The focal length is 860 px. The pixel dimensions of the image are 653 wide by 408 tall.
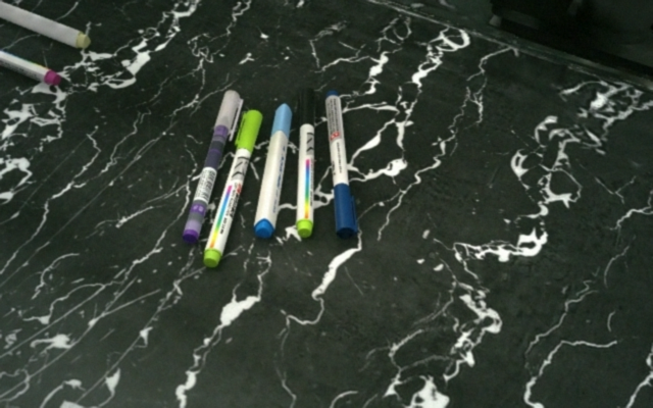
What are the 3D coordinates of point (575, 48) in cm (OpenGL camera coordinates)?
(20.8, 13.0, -71.9)

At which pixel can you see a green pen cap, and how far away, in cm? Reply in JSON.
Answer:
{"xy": [247, 134], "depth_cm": 59.6}

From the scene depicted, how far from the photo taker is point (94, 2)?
2.356 feet

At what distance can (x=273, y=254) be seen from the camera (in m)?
0.54

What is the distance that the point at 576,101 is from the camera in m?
0.66

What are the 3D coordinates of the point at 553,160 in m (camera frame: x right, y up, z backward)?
(0.162, 0.031, -0.614)

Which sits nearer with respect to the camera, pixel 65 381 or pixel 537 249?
pixel 65 381

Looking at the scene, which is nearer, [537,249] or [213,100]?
[537,249]

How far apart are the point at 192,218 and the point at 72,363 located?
117mm

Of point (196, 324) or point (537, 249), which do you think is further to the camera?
point (537, 249)

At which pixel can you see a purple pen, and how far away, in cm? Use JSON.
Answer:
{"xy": [190, 232], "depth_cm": 53.0}

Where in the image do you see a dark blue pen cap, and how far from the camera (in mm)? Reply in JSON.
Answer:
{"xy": [346, 216], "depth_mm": 546}

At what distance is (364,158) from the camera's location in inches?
23.73

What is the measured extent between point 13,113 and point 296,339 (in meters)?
0.28

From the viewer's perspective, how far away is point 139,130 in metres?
0.61

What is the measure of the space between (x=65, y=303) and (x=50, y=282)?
0.064 ft

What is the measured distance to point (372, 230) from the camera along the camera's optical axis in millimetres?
555

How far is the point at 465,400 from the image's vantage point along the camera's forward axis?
470mm

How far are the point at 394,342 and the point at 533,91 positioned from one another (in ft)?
0.89

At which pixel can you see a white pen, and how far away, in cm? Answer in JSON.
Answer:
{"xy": [308, 131], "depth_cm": 60.3}

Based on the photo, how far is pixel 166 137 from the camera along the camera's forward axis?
605 millimetres
